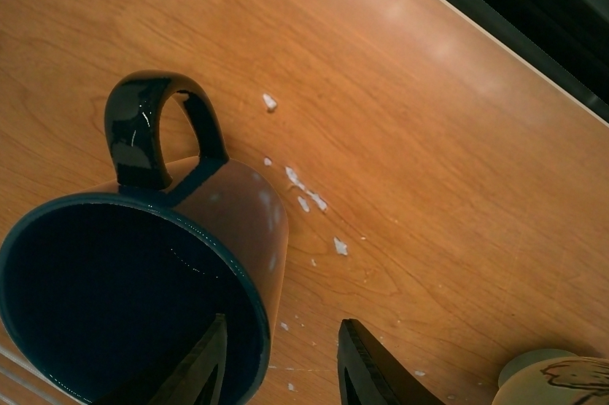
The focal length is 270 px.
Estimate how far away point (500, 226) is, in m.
0.147
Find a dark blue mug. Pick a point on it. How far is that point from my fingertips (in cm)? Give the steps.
Where the fingertips would meet: pixel (282, 337), depth ≈ 8.9 cm
Dark blue mug: pixel (59, 302), depth ≈ 10.5 cm
Forward = object depth - fingertip depth = 10.5 - 8.9 = 1.6 cm
Right of the fingertips ≈ -8.6 cm
Down from the fingertips ≈ -0.5 cm
Total distance = √(forward² + right² + down²) = √(1.6² + (-8.6)² + (-0.5)²) = 8.8 cm
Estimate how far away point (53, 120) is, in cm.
15.8
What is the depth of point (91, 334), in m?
0.112
